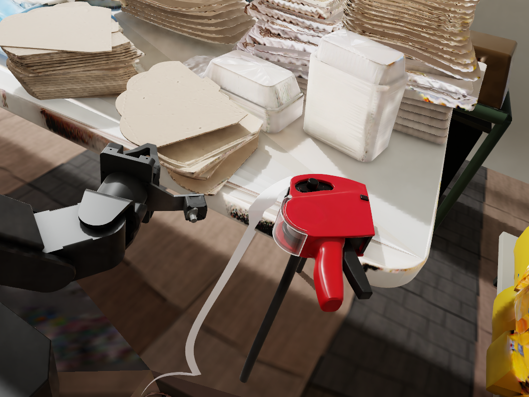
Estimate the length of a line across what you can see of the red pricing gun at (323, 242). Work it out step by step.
Actual span ≈ 13.1 cm
Endpoints: (274, 240), (368, 244)
Apparent span = √((368 - 274)² + (244 - 240)²) = 94 px
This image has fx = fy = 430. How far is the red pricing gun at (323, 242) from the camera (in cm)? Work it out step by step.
Depth = focal length × actual span / apparent span = 430 × 13.1 / 94 = 59.9 cm
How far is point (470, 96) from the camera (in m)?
0.82
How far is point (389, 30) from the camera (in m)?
0.80
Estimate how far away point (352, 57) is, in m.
0.71
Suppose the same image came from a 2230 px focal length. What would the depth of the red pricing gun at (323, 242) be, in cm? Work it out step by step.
Depth = focal length × actual span / apparent span = 2230 × 13.1 / 94 = 310.8 cm
